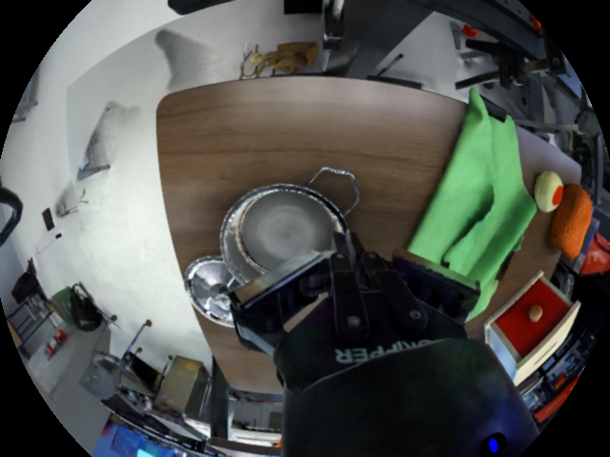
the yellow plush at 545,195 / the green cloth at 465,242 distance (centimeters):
14.3
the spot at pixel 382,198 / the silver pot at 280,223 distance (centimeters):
8.8
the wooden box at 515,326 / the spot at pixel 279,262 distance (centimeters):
36.4
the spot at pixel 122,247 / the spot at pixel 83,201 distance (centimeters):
46.2
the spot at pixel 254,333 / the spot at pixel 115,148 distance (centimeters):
128.9
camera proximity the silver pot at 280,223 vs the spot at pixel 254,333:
spot at pixel 254,333
